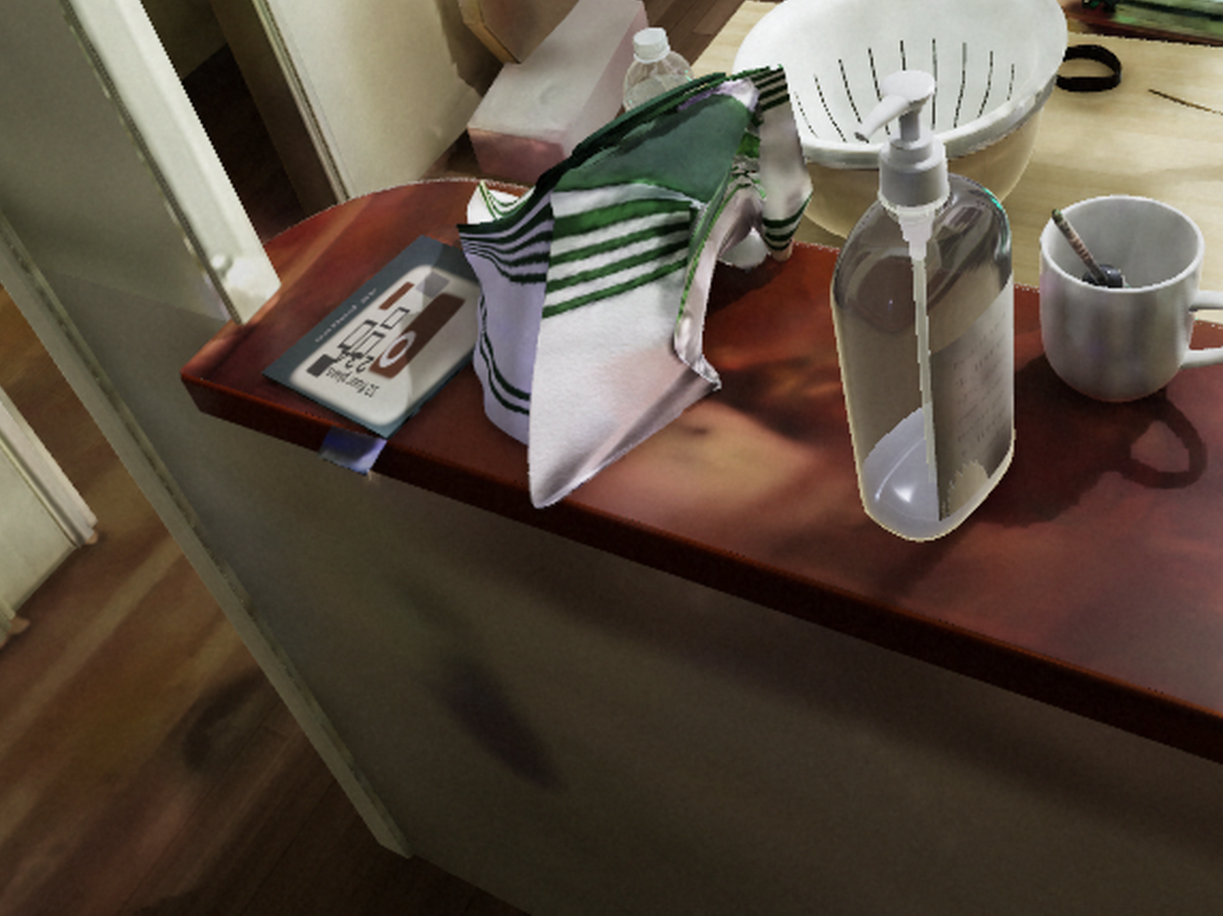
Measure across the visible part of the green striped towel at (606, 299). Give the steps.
Actual size ≈ 24.7 cm
Endpoints: (474, 364), (808, 202)
Apparent size = √((808 - 474)² + (364 - 202)²) = 371 px
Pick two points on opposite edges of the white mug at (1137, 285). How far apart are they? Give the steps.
Actual size ≈ 10.8 cm
Endpoints: (1102, 196), (1173, 377)
Apparent size = √((1173 - 1102)² + (377 - 196)²) = 194 px
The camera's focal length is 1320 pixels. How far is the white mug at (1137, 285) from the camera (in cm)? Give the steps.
Depth = focal length × actual size / apparent size = 1320 × 10.8 / 194 = 73.5 cm
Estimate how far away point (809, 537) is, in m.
0.738
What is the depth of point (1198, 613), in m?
0.655
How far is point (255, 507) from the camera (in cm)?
122.8
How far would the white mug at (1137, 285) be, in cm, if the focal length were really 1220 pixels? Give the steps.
Depth = focal length × actual size / apparent size = 1220 × 10.8 / 194 = 67.9 cm
